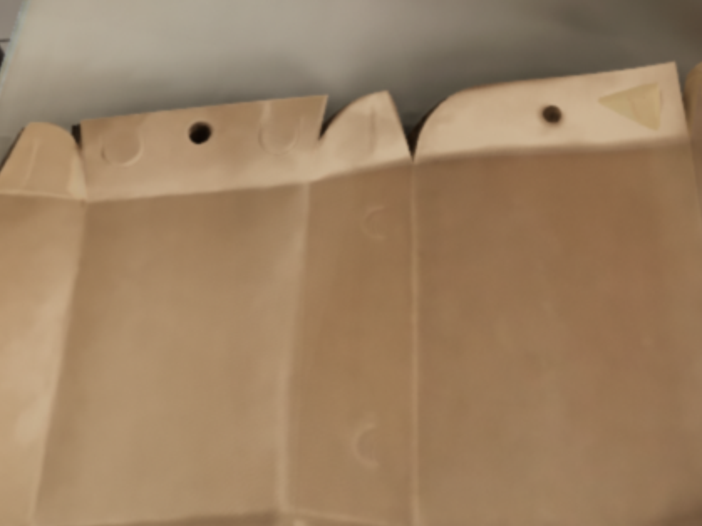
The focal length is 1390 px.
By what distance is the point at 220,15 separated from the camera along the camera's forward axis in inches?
29.76

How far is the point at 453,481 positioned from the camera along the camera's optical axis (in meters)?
0.55

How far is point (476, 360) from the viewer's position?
582 millimetres

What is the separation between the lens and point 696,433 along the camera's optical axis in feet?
1.81

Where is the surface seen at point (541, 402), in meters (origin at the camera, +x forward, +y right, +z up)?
(0.567, 0.077, -0.057)

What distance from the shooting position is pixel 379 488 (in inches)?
21.45

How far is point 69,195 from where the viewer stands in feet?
2.19

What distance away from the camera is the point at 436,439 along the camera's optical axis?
0.56 m

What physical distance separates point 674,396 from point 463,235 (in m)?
0.12

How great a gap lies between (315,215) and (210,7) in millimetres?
180

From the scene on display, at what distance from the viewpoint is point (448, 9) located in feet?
2.42

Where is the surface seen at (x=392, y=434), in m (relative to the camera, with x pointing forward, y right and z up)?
(0.560, 0.017, -0.070)

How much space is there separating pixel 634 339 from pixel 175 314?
0.20 meters

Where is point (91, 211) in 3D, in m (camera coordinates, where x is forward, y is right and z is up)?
(0.660, -0.124, 0.024)

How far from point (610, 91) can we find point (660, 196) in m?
0.06

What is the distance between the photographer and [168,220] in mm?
651
